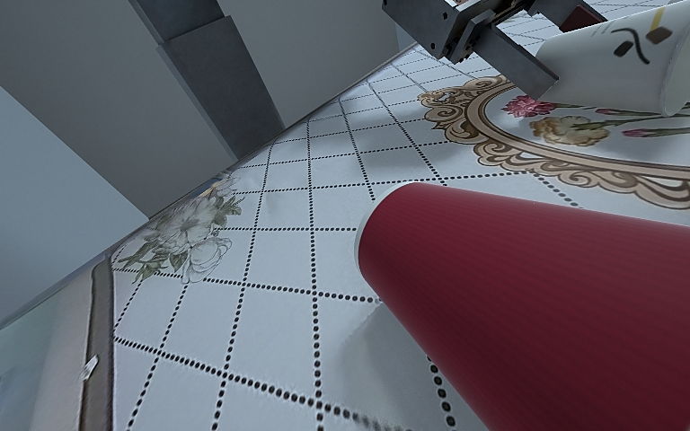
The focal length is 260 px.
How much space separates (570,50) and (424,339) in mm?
250

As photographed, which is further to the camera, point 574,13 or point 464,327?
point 574,13

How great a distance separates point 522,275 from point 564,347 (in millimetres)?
17

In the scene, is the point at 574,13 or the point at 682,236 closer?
the point at 682,236

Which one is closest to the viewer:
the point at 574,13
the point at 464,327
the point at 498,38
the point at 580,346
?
the point at 580,346

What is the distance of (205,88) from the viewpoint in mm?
520

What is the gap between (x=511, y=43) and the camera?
8.44 inches

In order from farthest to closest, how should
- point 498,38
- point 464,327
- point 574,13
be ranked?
1. point 574,13
2. point 498,38
3. point 464,327

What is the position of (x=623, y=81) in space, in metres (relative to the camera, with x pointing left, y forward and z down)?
(-0.190, 0.180, -0.092)

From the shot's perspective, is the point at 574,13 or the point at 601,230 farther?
the point at 574,13

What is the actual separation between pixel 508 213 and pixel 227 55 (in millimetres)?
610

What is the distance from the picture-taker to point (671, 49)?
0.157 meters

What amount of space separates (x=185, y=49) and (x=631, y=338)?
25.18 inches

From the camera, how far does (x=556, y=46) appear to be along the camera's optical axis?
8.38 inches

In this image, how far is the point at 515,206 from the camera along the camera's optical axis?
0.279ft

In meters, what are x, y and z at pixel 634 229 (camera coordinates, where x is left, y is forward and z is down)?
(-0.069, 0.063, 0.003)

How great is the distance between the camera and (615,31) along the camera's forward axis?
0.182m

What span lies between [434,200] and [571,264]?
0.165 feet

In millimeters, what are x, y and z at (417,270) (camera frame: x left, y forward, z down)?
(-25, 91, 19)

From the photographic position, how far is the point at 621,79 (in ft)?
0.593

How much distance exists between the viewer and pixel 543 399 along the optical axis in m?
0.055

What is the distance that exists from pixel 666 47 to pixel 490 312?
221mm

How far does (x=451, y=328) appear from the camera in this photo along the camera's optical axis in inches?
3.03
